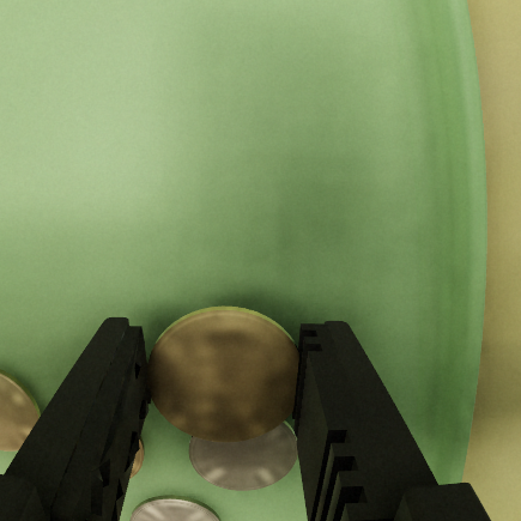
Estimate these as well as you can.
From where the camera stands, is the token at (8, 417) or the coin at (253, 364) closer?
Answer:
coin
What's the minimum gripper opening that fits around the coin at (253, 364) in m? Digits only.
Answer:
0.022
